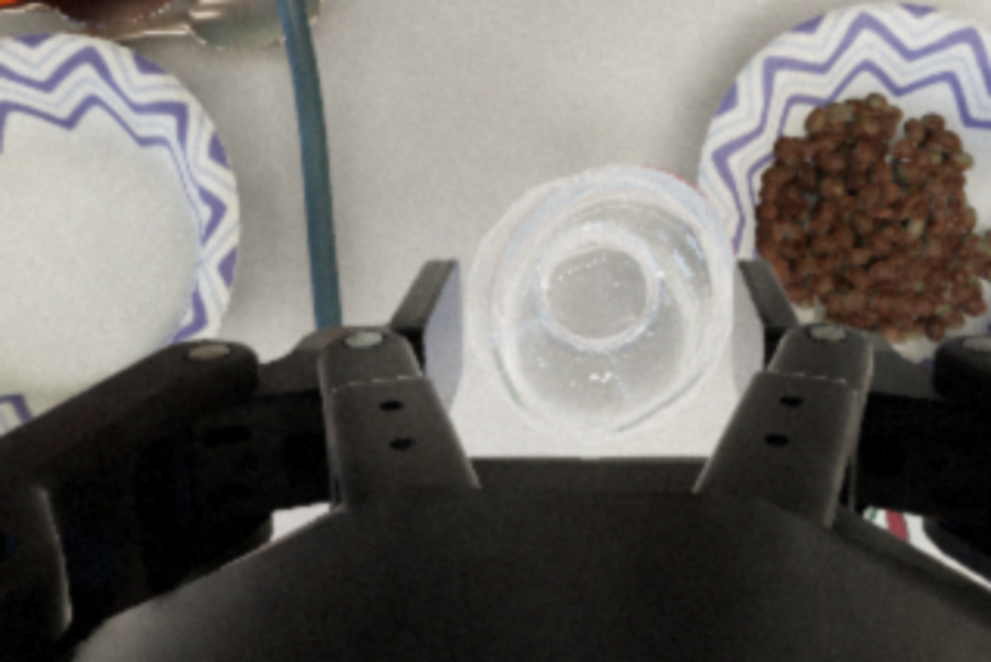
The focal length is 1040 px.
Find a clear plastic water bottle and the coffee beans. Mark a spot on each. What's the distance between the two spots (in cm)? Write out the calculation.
Clear plastic water bottle: at (604, 358), depth ≈ 20.7 cm
Coffee beans: at (834, 200), depth ≈ 38.3 cm
Gap in the image plane ≈ 8.8 cm
Depth gap = 38.3 − 20.7 = 17.6 cm
Distance = √(gap in the image plane² + depth gap²) = √(8.8² + 17.6²) = 19.7 cm
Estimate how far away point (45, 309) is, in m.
0.38
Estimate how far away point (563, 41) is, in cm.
40.8
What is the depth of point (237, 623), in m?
0.04
